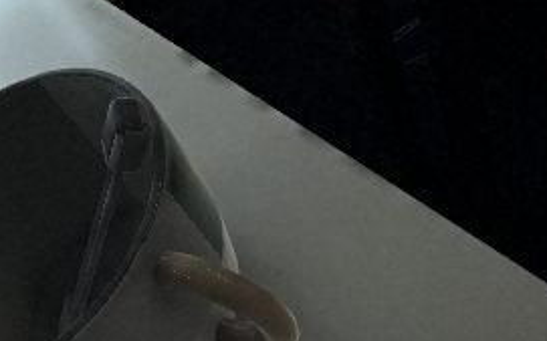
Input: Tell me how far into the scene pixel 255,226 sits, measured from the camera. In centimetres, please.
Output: Along the camera's viewing axis, pixel 255,226 is 30.6 cm out.
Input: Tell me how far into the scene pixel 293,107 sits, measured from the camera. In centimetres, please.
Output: Along the camera's viewing axis, pixel 293,107 is 153.7 cm out.
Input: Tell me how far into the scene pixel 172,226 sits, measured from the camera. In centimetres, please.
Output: Along the camera's viewing axis, pixel 172,226 is 20.2 cm out.
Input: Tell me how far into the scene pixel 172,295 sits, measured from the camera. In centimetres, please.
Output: Along the camera's viewing axis, pixel 172,295 is 20.4 cm out.
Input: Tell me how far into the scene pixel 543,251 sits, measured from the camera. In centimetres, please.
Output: Along the camera's viewing axis, pixel 543,251 is 115.2 cm out.
